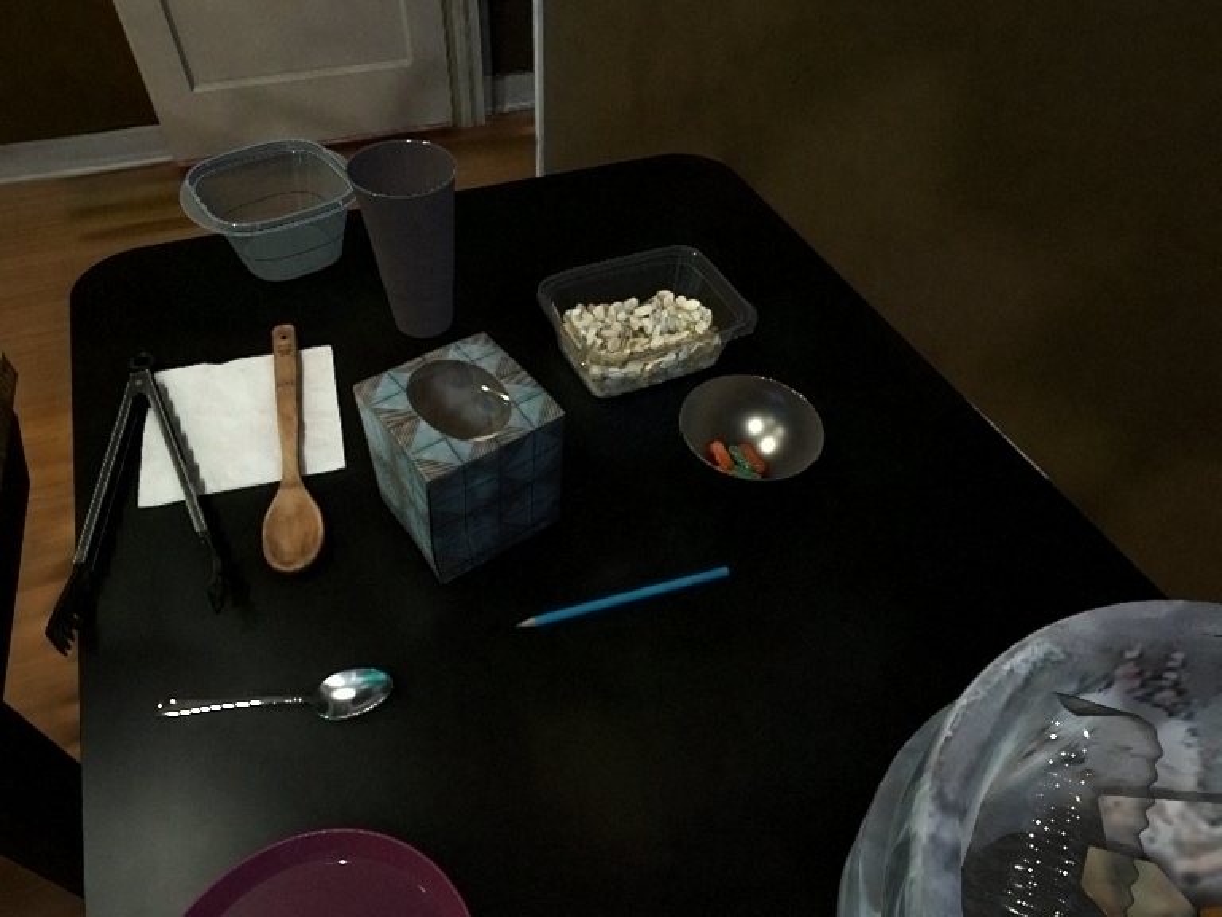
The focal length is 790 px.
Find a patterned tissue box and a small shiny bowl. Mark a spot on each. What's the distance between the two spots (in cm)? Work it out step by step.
Patterned tissue box: pixel (449, 502), depth ≈ 55.5 cm
Small shiny bowl: pixel (740, 413), depth ≈ 73.4 cm
Gap in the image plane ≈ 24.4 cm
Depth gap = 73.4 − 55.5 = 17.9 cm
Total distance = √(gap in the image plane² + depth gap²) = √(24.4² + 17.9²) = 30.3 cm
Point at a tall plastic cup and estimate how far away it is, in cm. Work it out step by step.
Position in the image: (422, 209)
Edges: (391, 140), (452, 318)
Size in pixels = √((452 − 391)² + (318 − 140)²) = 188 px
Physical size ≈ 17.3 cm
Distance from the camera = focal length × physical size / size in pixels = 790 × 17.3 / 188 = 72.7 cm
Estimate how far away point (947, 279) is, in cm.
78.7
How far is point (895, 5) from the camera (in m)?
0.753
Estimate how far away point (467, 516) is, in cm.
58.2
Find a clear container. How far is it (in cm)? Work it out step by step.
Position in the image: (656, 276)
Edges: (558, 342), (736, 289)
Size in pixels = √((736 − 558)² + (342 − 289)²) = 186 px
Physical size ≈ 18.4 cm
Distance from the camera = focal length × physical size / size in pixels = 790 × 18.4 / 186 = 78.2 cm
